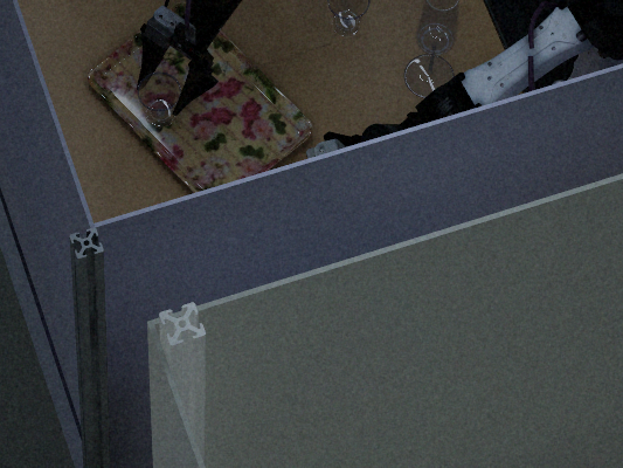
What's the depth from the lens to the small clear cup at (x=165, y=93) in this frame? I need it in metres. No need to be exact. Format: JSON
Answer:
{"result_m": 4.0}
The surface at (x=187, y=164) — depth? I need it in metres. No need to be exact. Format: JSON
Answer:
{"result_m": 4.0}
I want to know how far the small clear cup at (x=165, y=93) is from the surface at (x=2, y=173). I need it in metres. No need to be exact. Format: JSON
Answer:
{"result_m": 0.3}
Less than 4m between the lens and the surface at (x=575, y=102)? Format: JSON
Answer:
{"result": true}
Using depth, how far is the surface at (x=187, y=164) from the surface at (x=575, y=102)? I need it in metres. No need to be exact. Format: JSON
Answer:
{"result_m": 1.0}
